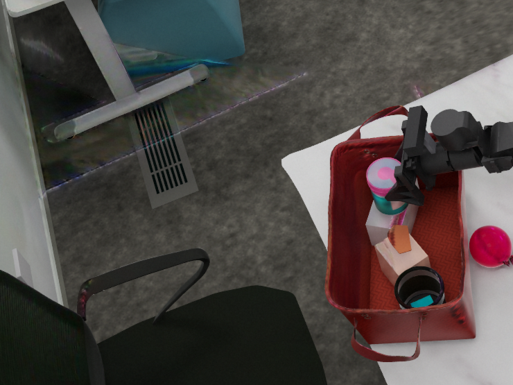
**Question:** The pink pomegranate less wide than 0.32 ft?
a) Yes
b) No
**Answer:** a

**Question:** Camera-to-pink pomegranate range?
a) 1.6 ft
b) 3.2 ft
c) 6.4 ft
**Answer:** c

